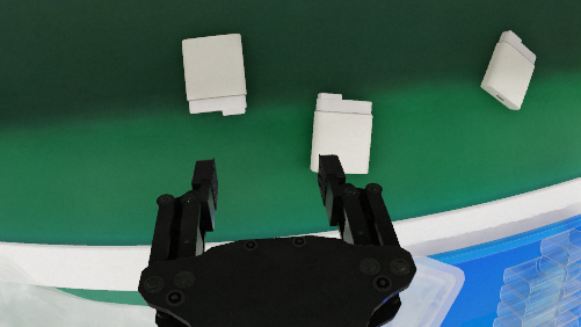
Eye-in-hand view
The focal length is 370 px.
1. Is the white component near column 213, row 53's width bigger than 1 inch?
Yes.
